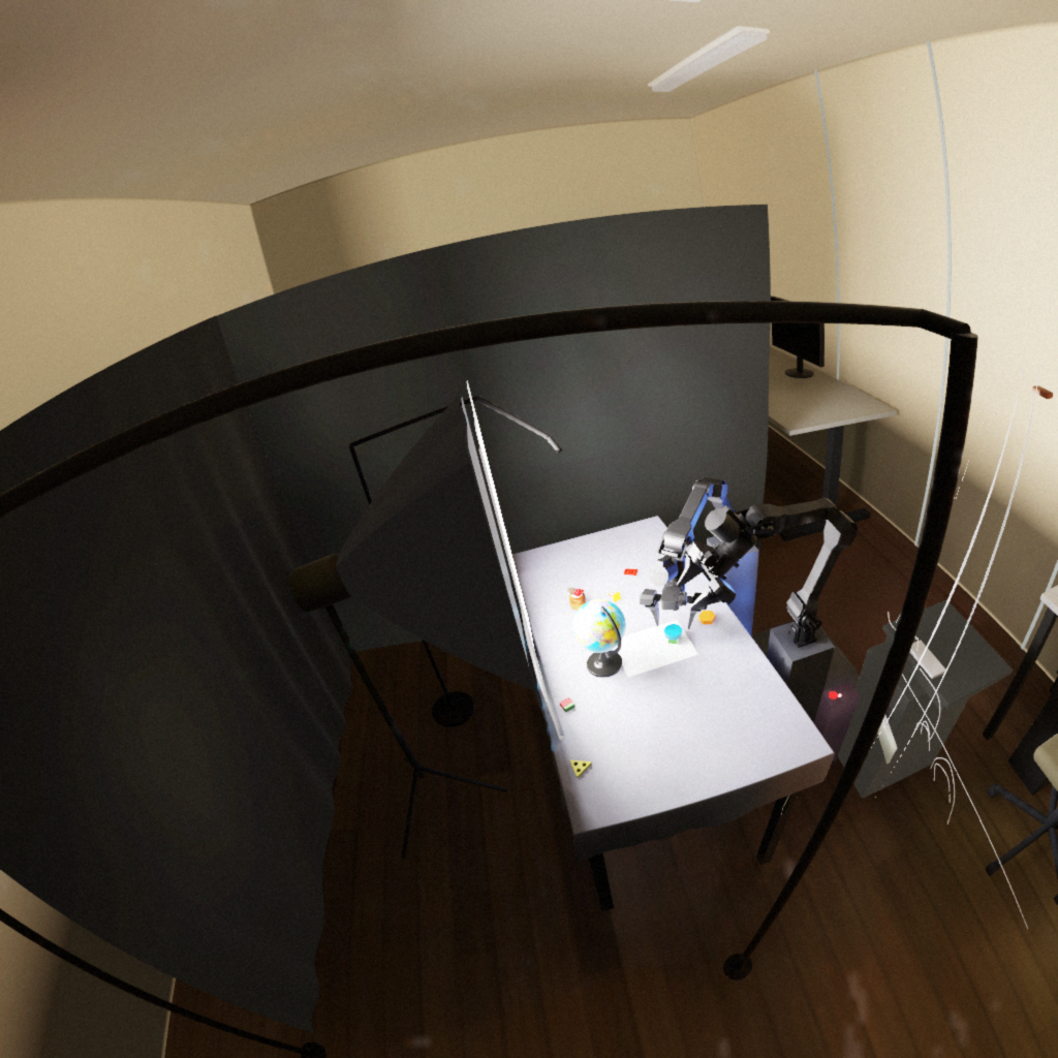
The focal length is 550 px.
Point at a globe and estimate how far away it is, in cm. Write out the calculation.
Position in the image: (595, 626)
Edges: (575, 638), (623, 638)
Span in the image = 623 - 575 = 48 px
Real span ~ 12.2 cm
Depth = focal length * real span / span in the image = 550 * 12.2 / 48 = 139.8 cm
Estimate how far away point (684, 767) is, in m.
1.139
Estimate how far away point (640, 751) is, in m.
1.203
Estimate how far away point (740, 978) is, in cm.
116.5
